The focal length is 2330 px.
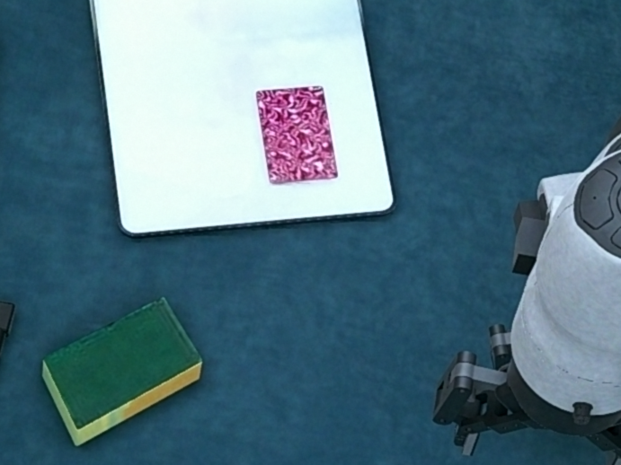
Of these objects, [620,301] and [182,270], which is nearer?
[620,301]

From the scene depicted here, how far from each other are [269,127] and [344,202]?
0.090 meters

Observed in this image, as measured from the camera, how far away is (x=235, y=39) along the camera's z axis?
6.375 feet

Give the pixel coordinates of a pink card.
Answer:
(295, 113)

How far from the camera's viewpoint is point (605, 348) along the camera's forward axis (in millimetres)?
1243

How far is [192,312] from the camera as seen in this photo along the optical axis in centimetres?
183.2

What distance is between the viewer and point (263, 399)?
180.4 cm

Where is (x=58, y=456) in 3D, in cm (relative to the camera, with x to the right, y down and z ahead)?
(-19.1, 17.0, 176.7)

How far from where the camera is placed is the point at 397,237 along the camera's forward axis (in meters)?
1.879

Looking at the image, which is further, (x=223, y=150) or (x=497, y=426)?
(x=223, y=150)

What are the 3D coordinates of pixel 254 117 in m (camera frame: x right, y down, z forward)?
(-0.046, -0.095, 1.911)

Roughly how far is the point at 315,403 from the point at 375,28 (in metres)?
0.350

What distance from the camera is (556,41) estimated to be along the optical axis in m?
1.979

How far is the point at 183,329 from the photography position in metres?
1.794

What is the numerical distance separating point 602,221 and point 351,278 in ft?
2.254

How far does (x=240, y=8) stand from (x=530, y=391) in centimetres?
70.0

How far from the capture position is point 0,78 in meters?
1.913
